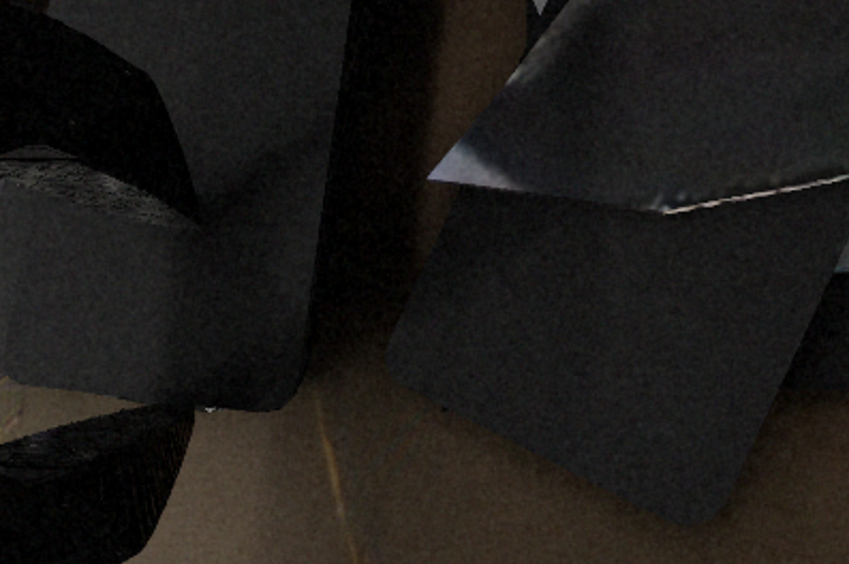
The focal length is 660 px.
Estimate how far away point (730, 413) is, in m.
0.184
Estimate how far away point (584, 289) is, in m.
0.205
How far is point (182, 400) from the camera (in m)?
0.187
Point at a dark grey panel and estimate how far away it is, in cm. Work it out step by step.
Location: (490, 315)
Edges: (455, 198), (793, 356)
Span in the image = √((793 − 455)² + (356 − 198)²) = 373 px
Real span ≈ 11.3 cm
Depth = focal length × real span ÷ span in the image = 660 × 11.3 ÷ 373 = 20.0 cm
